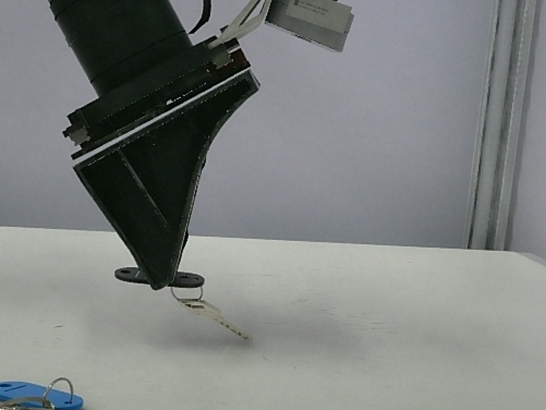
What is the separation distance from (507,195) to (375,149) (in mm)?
141

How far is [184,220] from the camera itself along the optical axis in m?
0.447

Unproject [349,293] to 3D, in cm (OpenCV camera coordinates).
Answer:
(5.5, 6.5, 64.2)

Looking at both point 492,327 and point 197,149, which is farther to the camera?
point 492,327

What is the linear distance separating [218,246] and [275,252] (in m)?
0.050

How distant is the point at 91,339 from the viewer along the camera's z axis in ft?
1.579

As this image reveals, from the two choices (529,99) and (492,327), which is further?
(529,99)

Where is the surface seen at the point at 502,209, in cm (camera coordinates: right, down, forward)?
(23.4, 0.5, 90.8)

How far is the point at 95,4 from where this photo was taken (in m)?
0.422

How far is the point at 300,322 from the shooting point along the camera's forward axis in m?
0.556

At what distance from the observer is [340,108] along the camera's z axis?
0.895 metres

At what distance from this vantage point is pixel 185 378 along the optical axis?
1.430ft

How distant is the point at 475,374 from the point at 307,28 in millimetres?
212

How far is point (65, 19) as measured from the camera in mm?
431

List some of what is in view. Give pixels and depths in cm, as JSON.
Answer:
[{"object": "loose key", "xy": [207, 309], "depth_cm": 47.8}]

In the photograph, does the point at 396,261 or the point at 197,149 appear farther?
the point at 396,261

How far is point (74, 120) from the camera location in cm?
42.2

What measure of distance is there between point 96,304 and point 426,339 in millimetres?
208
